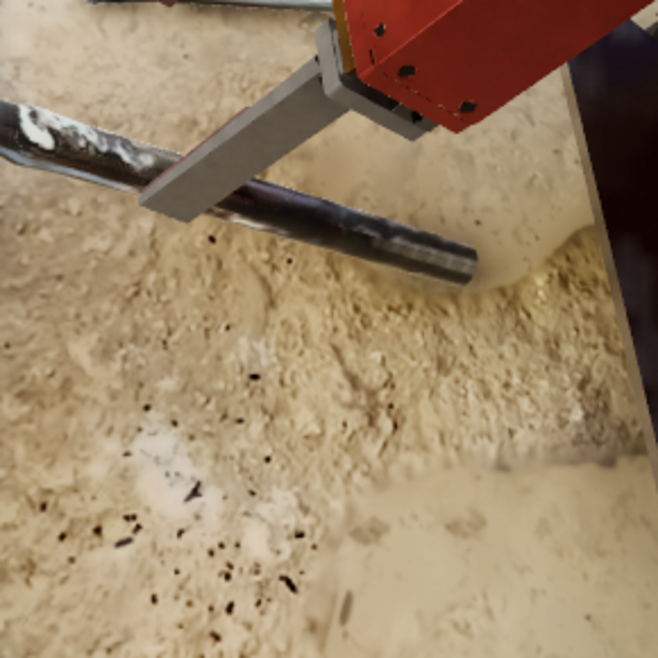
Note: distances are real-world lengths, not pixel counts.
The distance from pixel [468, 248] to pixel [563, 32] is 0.273 m.
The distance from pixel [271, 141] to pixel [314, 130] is 0.014 m.
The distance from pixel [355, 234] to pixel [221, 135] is 0.171 m.
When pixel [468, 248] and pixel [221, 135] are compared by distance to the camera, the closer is pixel [221, 135].
